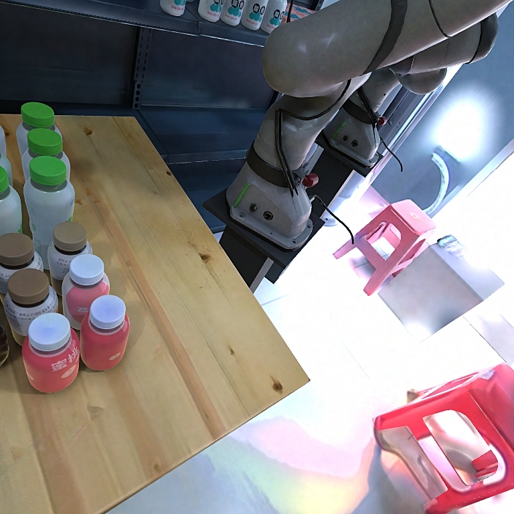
The longest visible dimension of the box at (461, 289) is 0.51 m.
Of the box at (461, 289) and the red plastic stool at (482, 402), nearest the camera position is the red plastic stool.
The estimated distance from the red plastic stool at (482, 402) to the box at (461, 289) is 0.63 m.
